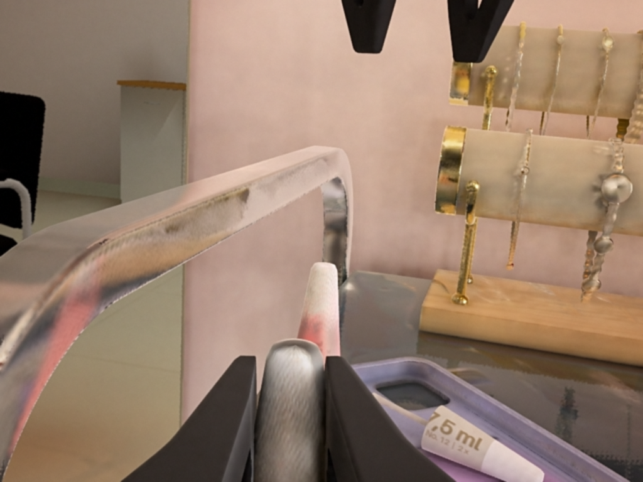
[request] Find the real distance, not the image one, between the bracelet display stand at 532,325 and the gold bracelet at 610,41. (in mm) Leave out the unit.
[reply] 178
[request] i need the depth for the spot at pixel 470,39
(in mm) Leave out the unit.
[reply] 256
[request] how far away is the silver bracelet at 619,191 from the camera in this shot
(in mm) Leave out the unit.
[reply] 382
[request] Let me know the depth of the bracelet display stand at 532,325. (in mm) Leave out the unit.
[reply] 418
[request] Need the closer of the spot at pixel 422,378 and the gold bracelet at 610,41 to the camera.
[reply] spot at pixel 422,378
